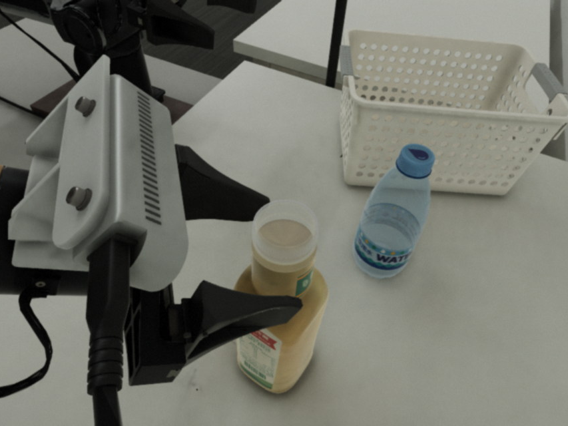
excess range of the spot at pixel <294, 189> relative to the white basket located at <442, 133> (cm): 7.6
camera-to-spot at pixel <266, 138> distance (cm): 60.6
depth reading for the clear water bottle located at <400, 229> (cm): 38.3
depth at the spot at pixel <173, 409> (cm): 35.7
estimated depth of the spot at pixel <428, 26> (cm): 89.4
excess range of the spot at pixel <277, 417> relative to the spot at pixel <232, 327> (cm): 13.5
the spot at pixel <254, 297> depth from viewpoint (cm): 20.7
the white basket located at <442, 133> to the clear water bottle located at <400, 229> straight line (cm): 15.5
